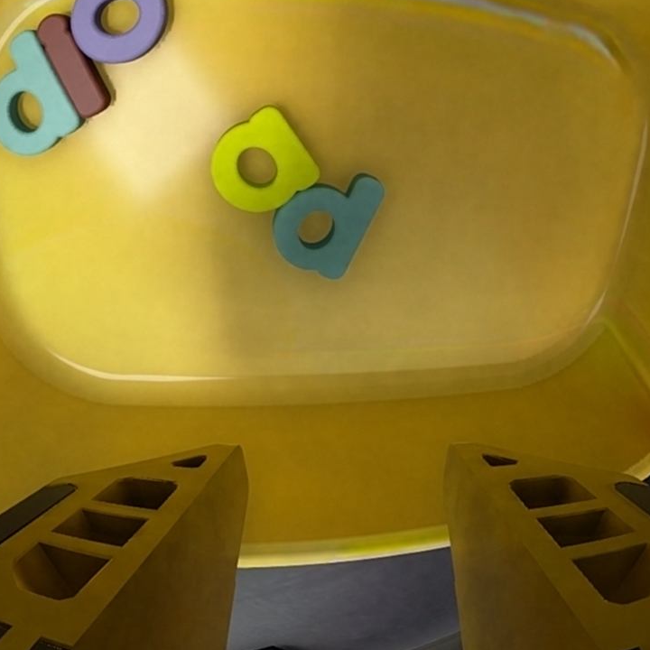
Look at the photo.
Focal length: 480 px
Input: Pixel x=402, y=41 is how far from the camera? Tell me briefly.
Output: The camera depth at pixel x=402, y=41 is 106 mm.
Input: I'm trying to figure out if pixel x=61, y=141 or pixel x=398, y=566 is closer to the camera. Which? Answer in a sentence.
Output: Comparing pixel x=61, y=141 and pixel x=398, y=566, the smaller distance from the camera belongs to pixel x=61, y=141.
Input: Pixel x=648, y=371 and pixel x=93, y=479: which of them is farther from the lens? Answer in a sentence.
Output: Of pixel x=648, y=371 and pixel x=93, y=479, the more remote from the camera is pixel x=648, y=371.
